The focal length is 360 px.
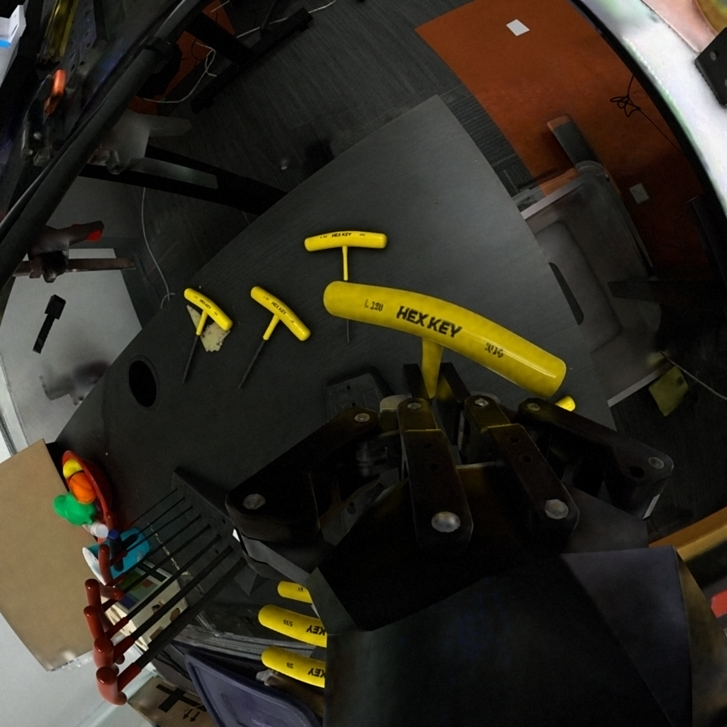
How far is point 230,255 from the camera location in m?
0.374

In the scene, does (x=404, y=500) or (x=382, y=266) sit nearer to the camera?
(x=404, y=500)

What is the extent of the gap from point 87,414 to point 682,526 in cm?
180.4

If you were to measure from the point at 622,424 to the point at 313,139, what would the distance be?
1.354 m

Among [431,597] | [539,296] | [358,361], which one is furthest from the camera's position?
[358,361]

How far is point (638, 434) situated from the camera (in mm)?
896

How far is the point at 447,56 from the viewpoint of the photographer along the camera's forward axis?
33.29 inches

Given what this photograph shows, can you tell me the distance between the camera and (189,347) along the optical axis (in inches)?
16.61

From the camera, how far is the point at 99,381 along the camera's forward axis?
0.521 metres

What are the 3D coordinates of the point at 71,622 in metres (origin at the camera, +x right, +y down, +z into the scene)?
(-0.713, 0.634, 0.519)

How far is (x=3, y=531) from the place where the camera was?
1.615 feet

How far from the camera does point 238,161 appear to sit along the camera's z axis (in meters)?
1.158

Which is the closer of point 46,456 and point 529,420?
point 529,420

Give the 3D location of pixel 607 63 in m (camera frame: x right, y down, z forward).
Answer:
(0.765, -0.941, 0.674)

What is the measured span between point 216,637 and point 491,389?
685 mm

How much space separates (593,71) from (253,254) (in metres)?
1.191

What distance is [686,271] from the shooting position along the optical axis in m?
0.434
